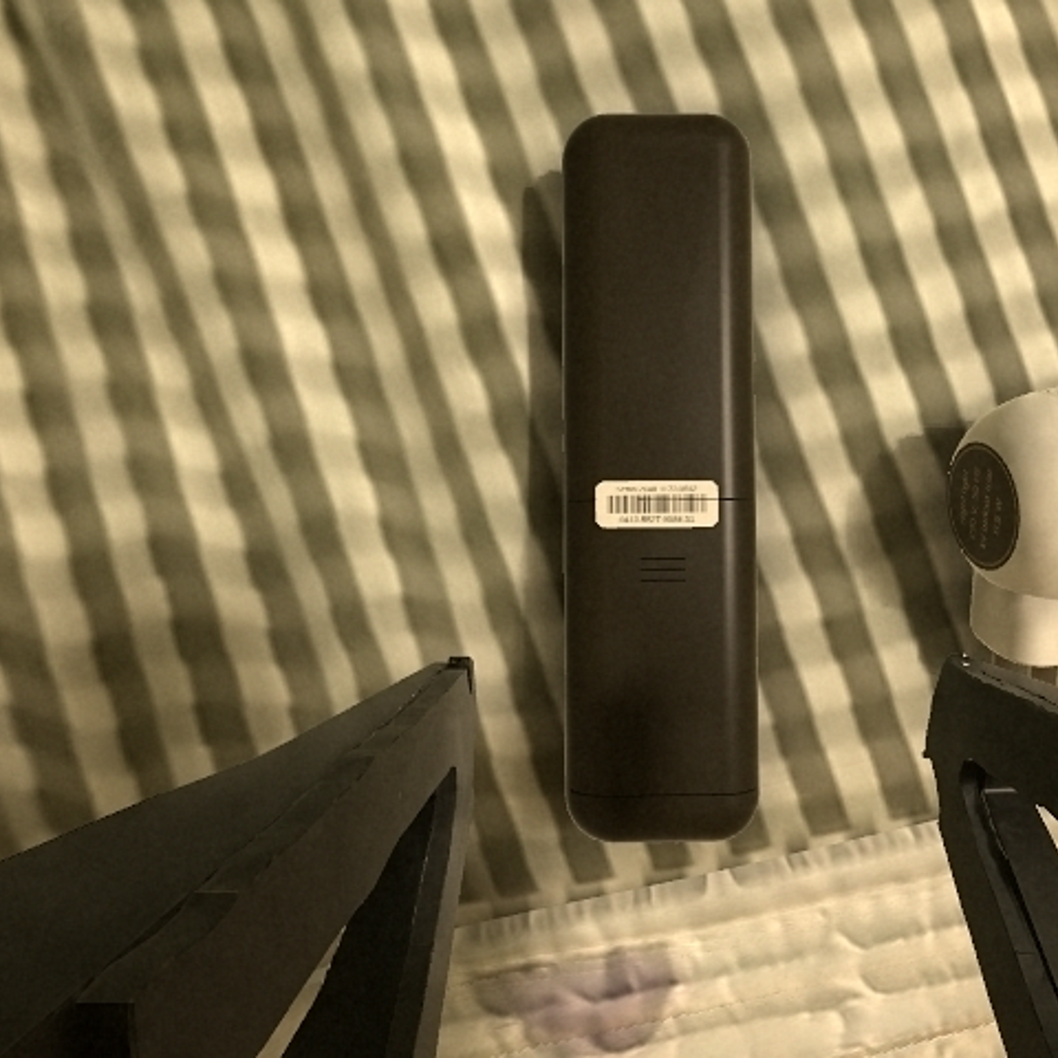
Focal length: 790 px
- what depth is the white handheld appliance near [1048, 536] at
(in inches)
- ~6 in
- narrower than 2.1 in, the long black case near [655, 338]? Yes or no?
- yes
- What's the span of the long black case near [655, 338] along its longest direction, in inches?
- ~6 in
